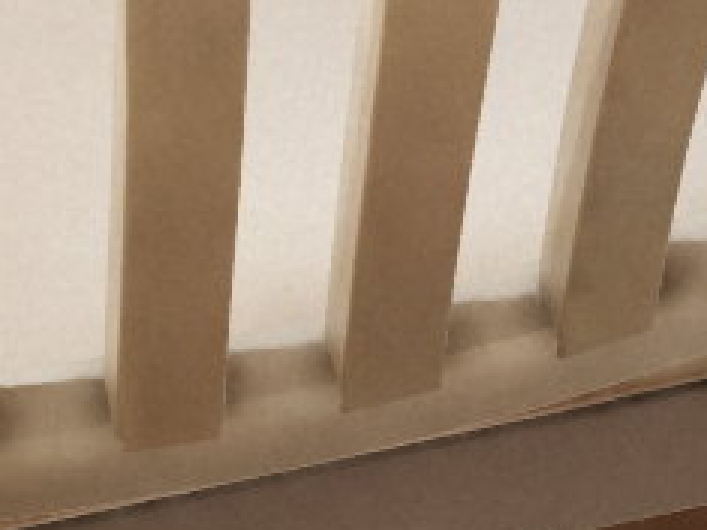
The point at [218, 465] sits 3.9 feet from the camera.
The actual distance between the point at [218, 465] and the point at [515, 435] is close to 0.4 feet.
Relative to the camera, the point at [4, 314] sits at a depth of 4.1 feet.
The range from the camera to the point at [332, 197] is 4.2 feet.
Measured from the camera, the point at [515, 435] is 4.1 feet away.
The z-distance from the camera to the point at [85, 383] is 3.8 feet.
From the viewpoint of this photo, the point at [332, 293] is 3.7 feet away.
